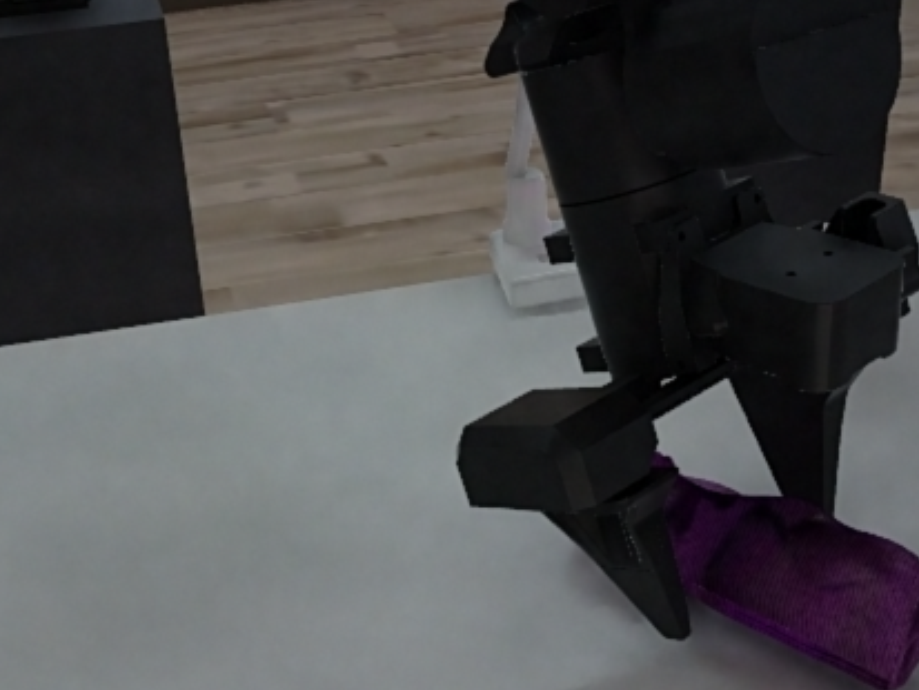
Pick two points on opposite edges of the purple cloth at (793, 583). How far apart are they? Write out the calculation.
Real span ≈ 4.9 cm
Opposite edges: (769, 636), (827, 514)
Span in pixels = sqrt((827 - 769)^2 + (636 - 514)^2) = 135 px
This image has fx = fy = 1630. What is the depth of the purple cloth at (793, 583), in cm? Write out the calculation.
Distance = focal length * real span / span in pixels = 1630 * 4.9 / 135 = 59.2 cm
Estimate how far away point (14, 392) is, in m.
0.773
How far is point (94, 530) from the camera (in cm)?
67.2
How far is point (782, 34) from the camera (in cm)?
45.8
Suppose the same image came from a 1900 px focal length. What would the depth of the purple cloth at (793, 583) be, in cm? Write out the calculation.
Distance = focal length * real span / span in pixels = 1900 * 4.9 / 135 = 69.0 cm
